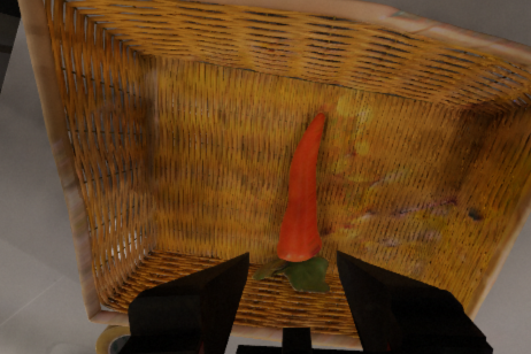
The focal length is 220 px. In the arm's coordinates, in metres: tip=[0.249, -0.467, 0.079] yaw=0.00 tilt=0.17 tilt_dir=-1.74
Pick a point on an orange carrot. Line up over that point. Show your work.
Orange carrot: at (295, 263)
Where the gripper would land: (294, 218)
Gap right in the picture ≈ 0.002 m
Gap up in the picture ≈ -0.063 m
Picture right, in the arm's axes = (cos(yaw), sin(yaw)) = (cos(0.00), sin(0.00)) = (1.000, 0.000)
Picture up, in the arm's axes = (-sin(yaw), cos(yaw)) = (0.000, 1.000)
Move = gap right * picture right + gap up * picture up = 0.002 * (1.000, 0.000) + (-0.063) * (0.000, 1.000) = (0.002, -0.063) m
New position = tip + move = (0.249, -0.467) + (0.002, -0.063) = (0.251, -0.530) m
Distance to move = sqrt(0.002^2 + (-0.063)^2) = 0.063 m
Already lined up (within 0.02 m)? 0.063 >= 0.02, so no
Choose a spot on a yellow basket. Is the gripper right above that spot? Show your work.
Yellow basket: at (241, 128)
Where the gripper would land: (294, 218)
Gap right in the picture ≈ -0.054 m
Gap up in the picture ≈ 0.085 m
Picture right, in the arm's axes = (cos(yaw), sin(yaw)) = (cos(0.00), sin(0.00)) = (1.000, 0.000)
Picture up, in the arm's axes = (-sin(yaw), cos(yaw)) = (0.000, 1.000)
Move = gap right * picture right + gap up * picture up = -0.054 * (1.000, 0.000) + 0.085 * (0.000, 1.000) = (-0.054, 0.085) m
New position = tip + move = (0.249, -0.467) + (-0.054, 0.085) = (0.195, -0.382) m
Distance to move = sqrt((-0.054)^2 + 0.085^2) = 0.101 m
Lined up (within 0.02 m)? 0.101 >= 0.02, so no
